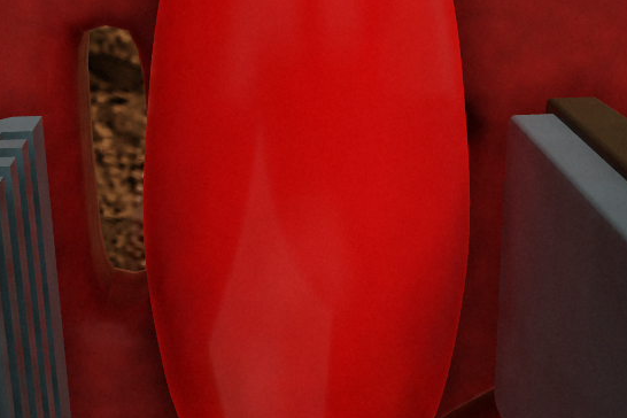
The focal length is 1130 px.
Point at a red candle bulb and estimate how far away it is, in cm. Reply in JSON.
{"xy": [280, 18], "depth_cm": 6.8}
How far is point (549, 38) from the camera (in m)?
0.093
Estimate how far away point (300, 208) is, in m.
0.072
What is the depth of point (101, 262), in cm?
10.8
